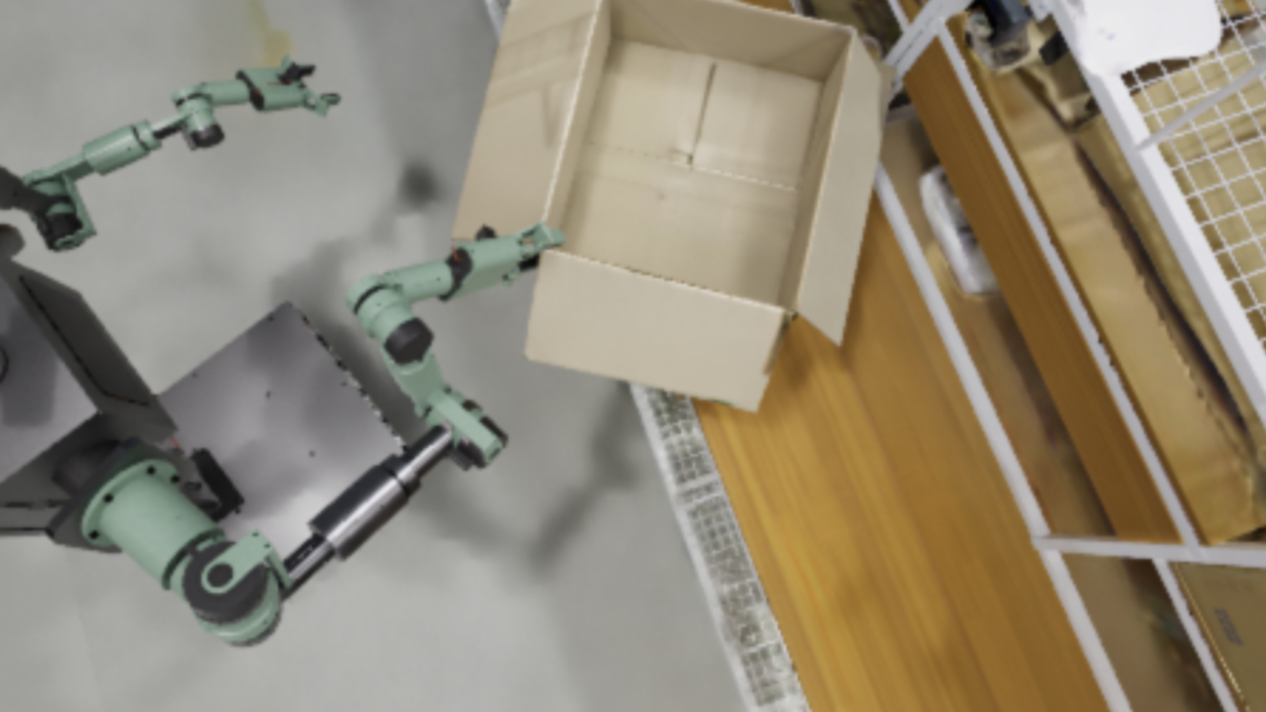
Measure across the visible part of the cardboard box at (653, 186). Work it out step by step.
Actual size ≈ 63.7 cm
Endpoints: (471, 147), (862, 232)
Apparent size = √((862 - 471)² + (232 - 147)²) = 400 px
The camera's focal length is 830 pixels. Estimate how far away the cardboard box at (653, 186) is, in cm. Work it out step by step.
Depth = focal length · actual size / apparent size = 830 · 63.7 / 400 = 132.2 cm
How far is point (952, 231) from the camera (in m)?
1.641
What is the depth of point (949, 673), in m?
1.547
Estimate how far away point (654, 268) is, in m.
1.378
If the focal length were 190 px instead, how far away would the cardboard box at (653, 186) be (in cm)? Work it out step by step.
Depth = focal length · actual size / apparent size = 190 · 63.7 / 400 = 30.3 cm
